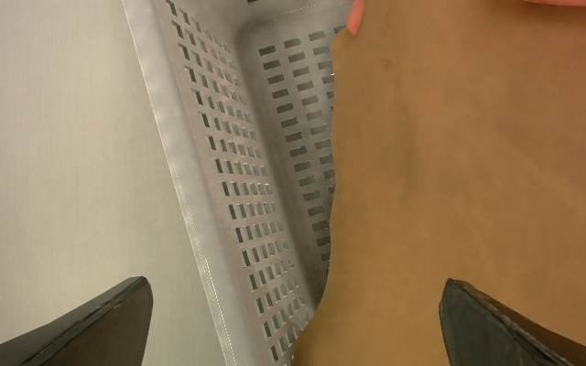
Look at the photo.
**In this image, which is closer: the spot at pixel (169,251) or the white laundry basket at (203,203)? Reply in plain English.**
Between the white laundry basket at (203,203) and the spot at pixel (169,251), the nearer to the camera turns out to be the white laundry basket at (203,203).

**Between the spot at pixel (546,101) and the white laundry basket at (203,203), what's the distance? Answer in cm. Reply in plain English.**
A straight line from the spot at pixel (546,101) to the white laundry basket at (203,203) would be 14.8 cm long.

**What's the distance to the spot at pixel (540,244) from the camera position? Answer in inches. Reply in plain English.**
The depth of the spot at pixel (540,244) is 9.6 in.

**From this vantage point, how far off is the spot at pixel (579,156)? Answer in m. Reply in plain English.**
The spot at pixel (579,156) is at a depth of 0.238 m.

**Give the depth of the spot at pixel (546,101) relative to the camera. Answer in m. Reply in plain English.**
From the viewpoint of this photo, the spot at pixel (546,101) is 0.236 m away.

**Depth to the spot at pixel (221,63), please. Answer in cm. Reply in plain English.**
The range from the camera to the spot at pixel (221,63) is 29.3 cm.

